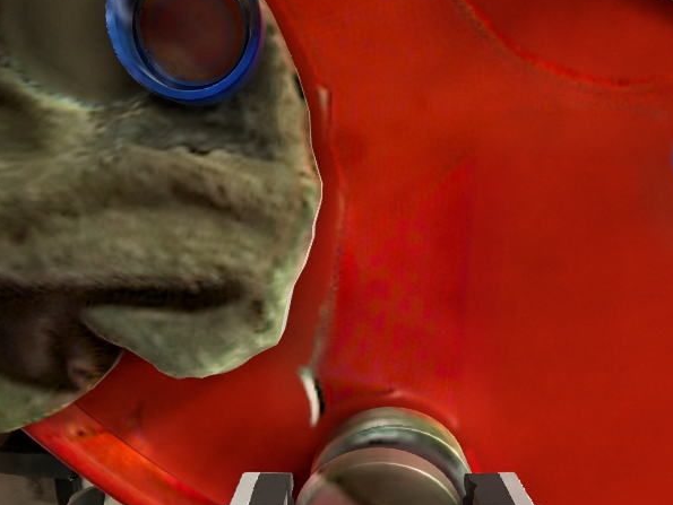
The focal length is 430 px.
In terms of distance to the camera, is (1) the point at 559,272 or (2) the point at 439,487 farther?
(1) the point at 559,272

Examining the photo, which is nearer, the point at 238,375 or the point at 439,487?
the point at 439,487

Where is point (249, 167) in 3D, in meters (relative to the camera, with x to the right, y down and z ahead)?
(-0.024, -0.023, 0.121)

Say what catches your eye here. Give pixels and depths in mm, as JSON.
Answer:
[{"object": "blue bottle cap", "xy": [193, 12], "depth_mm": 126}]

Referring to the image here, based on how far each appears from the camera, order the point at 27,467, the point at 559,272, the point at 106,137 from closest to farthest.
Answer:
the point at 106,137, the point at 559,272, the point at 27,467

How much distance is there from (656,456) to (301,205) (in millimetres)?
155

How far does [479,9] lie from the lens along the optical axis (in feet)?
0.43

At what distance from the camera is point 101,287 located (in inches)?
4.74

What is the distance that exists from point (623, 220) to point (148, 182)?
14.4 centimetres

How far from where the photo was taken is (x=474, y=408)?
14.7 cm

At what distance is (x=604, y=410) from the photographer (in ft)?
0.48

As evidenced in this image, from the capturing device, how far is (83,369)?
5.31 inches

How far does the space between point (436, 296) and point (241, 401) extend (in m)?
0.08

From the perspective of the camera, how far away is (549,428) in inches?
5.78

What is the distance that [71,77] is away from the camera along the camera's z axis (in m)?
0.13

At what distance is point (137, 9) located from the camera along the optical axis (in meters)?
0.12

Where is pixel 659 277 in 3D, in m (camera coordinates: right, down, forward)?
(0.109, 0.009, 0.139)
